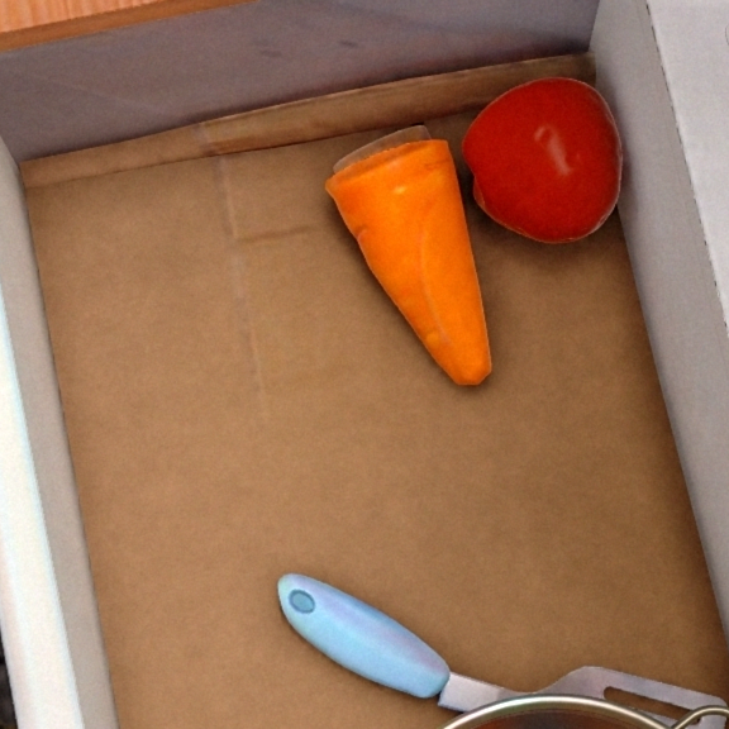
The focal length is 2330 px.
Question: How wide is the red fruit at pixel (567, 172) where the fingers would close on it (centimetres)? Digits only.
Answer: 3.7

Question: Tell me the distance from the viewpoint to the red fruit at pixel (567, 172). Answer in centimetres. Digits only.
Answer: 55.2

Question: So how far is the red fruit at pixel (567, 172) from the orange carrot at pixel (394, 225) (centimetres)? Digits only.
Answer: 4.3

